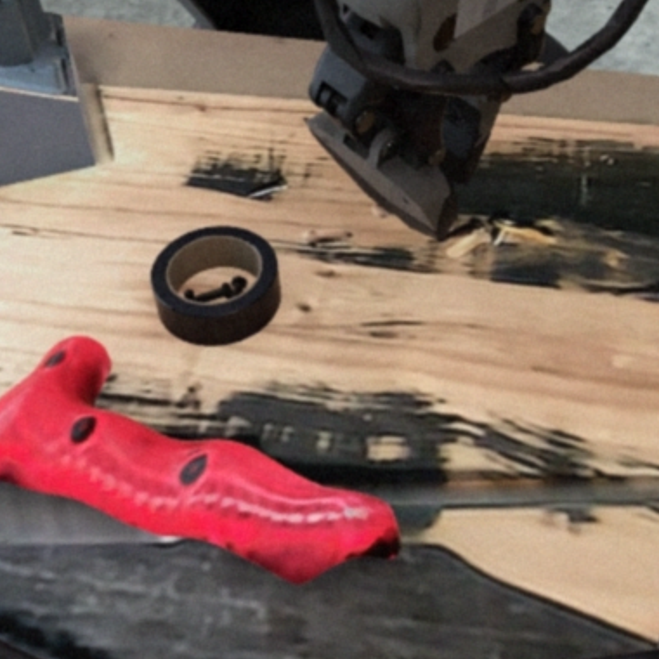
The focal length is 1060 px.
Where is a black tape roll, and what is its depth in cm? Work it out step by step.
Location: (255, 260)
Opposite edges: (154, 296), (279, 275)
Size in the image = sqrt((279 - 154)**2 + (296 - 275)**2) = 127 px
Real size ~ 4.6 cm
Distance = focal length * real size / size in the image = 1060 * 4.6 / 127 = 38.4 cm
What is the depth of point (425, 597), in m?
0.316
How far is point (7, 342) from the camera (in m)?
0.399
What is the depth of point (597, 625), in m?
0.307
